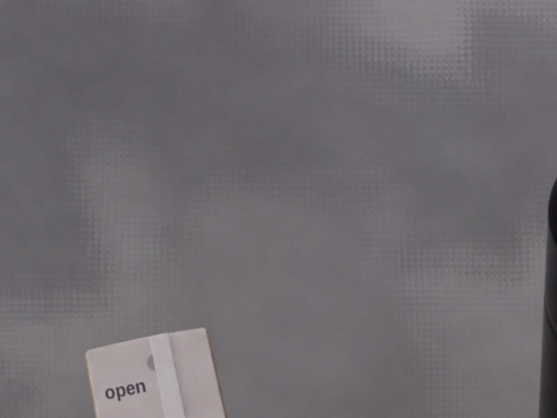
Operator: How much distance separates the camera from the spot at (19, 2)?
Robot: 96.7 centimetres
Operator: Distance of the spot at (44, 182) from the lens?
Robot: 90.4 centimetres
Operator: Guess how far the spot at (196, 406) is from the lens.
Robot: 67.4 centimetres
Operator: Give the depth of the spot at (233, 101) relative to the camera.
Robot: 92.5 centimetres
